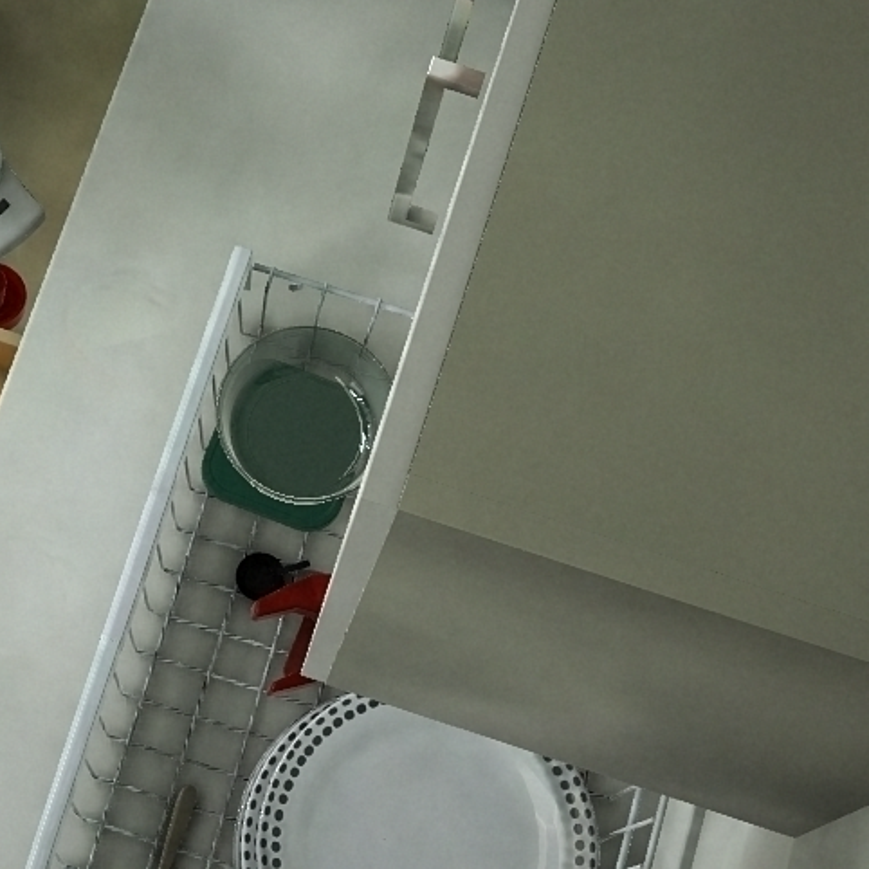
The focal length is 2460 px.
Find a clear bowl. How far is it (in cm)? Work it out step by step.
Pixel: (334, 395)
Opposite edges: (270, 497), (324, 328)
Span in the image = √((324 − 270)² + (497 − 328)²) = 177 px
Real span ≈ 15.0 cm
Depth = focal length × real span ÷ span in the image = 2460 × 15.0 ÷ 177 = 208.5 cm
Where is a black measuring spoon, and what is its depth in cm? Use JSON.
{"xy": [255, 574], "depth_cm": 202.8}
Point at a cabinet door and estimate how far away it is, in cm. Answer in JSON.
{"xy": [529, 13], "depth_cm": 119.3}
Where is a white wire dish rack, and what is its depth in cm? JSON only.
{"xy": [143, 561], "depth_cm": 189.7}
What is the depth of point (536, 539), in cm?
110.6
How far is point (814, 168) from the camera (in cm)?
117.3
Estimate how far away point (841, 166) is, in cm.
117.4
